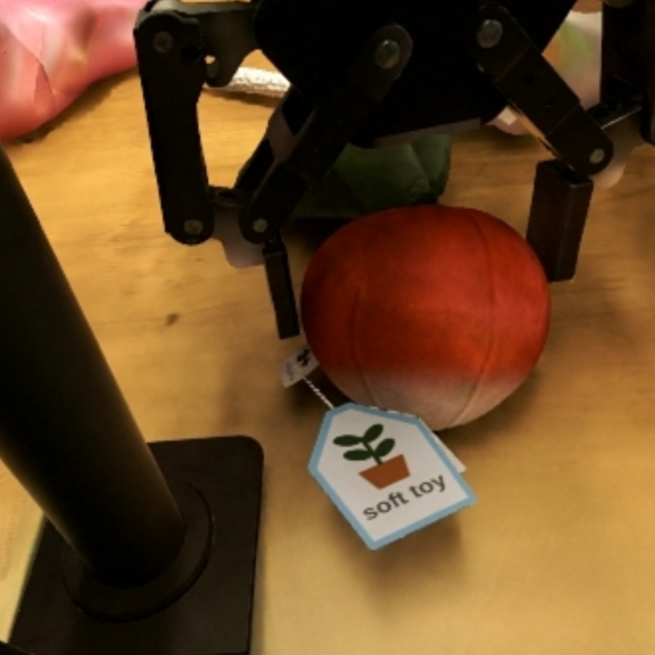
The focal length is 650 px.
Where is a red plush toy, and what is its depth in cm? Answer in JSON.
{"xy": [423, 288], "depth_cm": 18.6}
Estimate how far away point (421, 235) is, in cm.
19.3
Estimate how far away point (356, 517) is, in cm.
16.4
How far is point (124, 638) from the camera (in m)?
0.183
